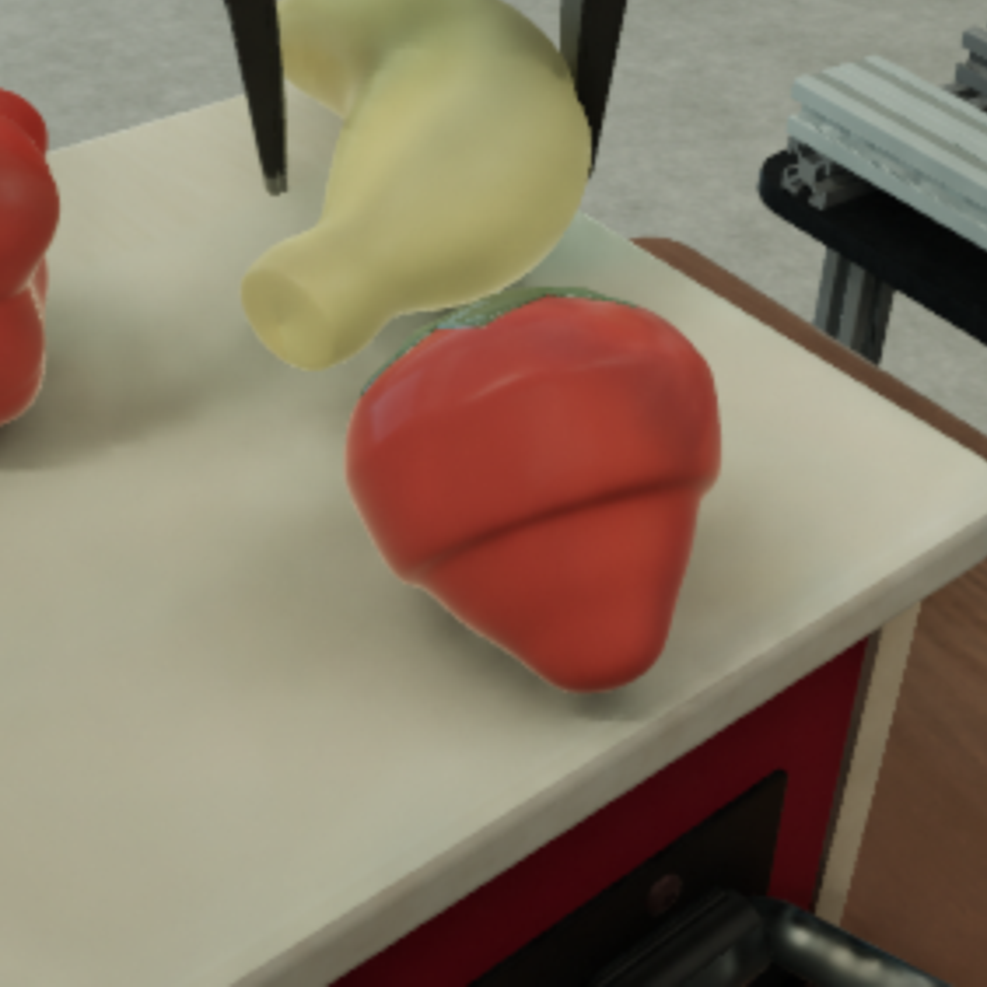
Prompt: How wide does the red strawberry @ (526, 463) measure in cm?
Response: 3.8 cm

Prompt: Depth to the yellow banana @ (435, 218), please. Answer in cm.
Response: 22.4 cm

Prompt: how far is it the yellow banana @ (435, 218) to the red strawberry @ (526, 463)
Answer in cm.
Response: 5.4 cm

Prompt: Camera distance of the red strawberry @ (526, 463) in cm?
Response: 18.2 cm

